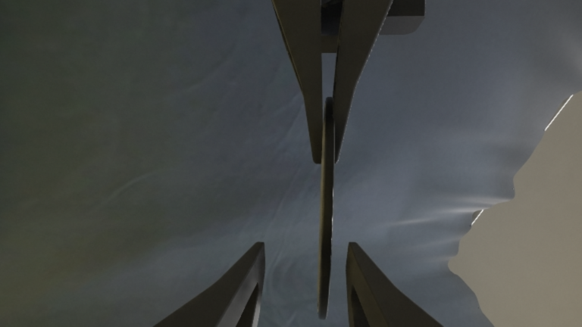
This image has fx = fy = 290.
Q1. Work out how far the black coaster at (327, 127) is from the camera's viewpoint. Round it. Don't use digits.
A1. Twelve centimetres.

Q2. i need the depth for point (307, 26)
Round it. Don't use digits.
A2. Eleven centimetres.

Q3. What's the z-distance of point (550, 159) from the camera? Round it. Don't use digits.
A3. One hundred fifty-three centimetres.

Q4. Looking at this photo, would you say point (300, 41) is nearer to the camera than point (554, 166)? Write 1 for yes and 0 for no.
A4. 1

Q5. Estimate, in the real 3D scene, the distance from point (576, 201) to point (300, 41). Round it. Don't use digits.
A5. One hundred ninety-five centimetres.

